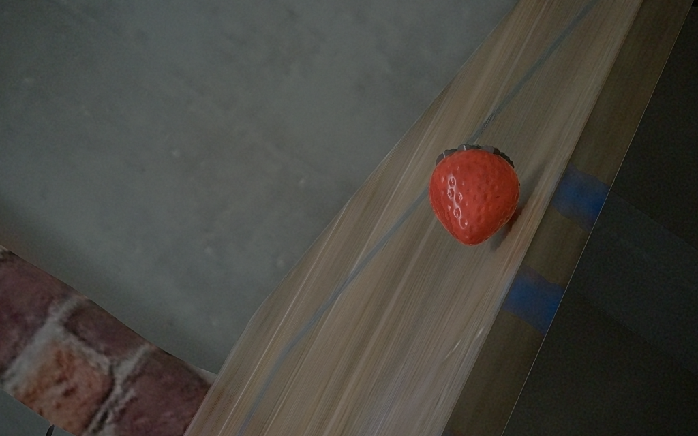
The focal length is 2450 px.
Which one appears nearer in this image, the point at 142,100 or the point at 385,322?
the point at 385,322

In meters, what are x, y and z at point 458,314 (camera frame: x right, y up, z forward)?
(0.050, -0.044, 1.111)

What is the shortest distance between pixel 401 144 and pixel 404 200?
208 mm

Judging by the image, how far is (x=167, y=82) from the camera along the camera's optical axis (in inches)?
71.61

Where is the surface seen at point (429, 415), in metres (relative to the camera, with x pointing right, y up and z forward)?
(0.034, -0.083, 1.026)

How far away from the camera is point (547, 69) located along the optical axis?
1.326 m

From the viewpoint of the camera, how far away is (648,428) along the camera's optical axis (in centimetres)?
186.5

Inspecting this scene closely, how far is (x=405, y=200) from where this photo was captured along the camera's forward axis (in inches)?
59.91

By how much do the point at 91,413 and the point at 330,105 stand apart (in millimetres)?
295

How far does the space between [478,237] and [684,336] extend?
611 mm

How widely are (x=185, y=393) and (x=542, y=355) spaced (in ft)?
0.906

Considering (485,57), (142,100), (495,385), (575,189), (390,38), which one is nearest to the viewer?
(495,385)

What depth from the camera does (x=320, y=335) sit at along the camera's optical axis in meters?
1.496

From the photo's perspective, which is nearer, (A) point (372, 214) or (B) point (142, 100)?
(A) point (372, 214)

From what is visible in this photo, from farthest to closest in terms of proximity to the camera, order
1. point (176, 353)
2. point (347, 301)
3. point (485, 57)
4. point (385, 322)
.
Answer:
point (176, 353), point (485, 57), point (347, 301), point (385, 322)

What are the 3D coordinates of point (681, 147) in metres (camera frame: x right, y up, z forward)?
(0.227, 0.048, 1.671)

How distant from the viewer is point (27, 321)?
6.051 ft

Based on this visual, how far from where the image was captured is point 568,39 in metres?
1.322

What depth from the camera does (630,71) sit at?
45.62 inches

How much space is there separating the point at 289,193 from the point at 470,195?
28.89 inches

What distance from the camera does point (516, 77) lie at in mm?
1416

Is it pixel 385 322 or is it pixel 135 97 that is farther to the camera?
pixel 135 97

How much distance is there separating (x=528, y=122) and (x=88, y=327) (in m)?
0.681
